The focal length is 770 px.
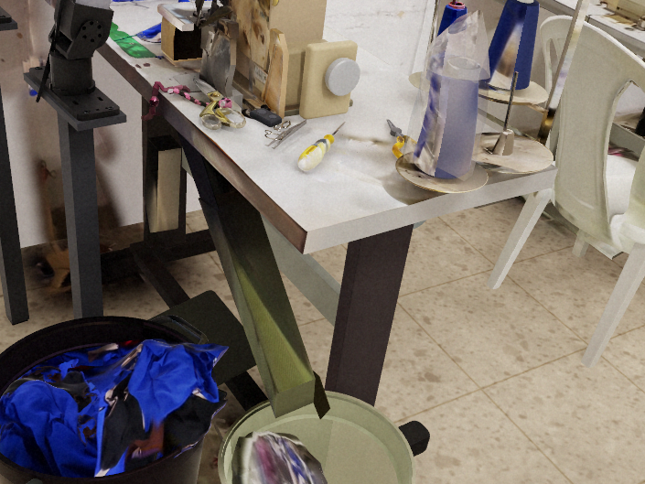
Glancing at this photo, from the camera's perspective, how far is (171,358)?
125.0 cm

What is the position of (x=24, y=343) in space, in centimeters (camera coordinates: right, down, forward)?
(-49.5, 16.9, 130.2)

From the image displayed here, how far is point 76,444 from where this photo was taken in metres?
1.151

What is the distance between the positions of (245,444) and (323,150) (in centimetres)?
53.6

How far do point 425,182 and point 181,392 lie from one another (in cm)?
49.0

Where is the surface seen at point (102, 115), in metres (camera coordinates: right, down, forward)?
(-0.339, -0.194, 1.209)

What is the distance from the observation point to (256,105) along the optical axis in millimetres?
1317

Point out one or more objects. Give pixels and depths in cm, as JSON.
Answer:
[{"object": "thread stand", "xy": [524, 159], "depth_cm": 118.4}, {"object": "sewing machine handwheel", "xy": [337, 78], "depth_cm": 126.7}, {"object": "blue thread cone", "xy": [465, 85], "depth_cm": 100.5}]

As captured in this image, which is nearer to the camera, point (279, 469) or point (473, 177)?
point (473, 177)

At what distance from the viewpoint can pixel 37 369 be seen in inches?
51.92

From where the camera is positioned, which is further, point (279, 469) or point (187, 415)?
point (279, 469)

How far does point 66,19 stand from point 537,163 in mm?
746

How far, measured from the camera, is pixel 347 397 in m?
1.453

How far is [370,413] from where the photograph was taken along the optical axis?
1.436 metres

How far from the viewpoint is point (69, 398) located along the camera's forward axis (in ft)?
4.043

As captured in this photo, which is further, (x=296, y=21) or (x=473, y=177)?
(x=296, y=21)

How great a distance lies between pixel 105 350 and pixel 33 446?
0.850 ft

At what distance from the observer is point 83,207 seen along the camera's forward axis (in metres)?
1.367
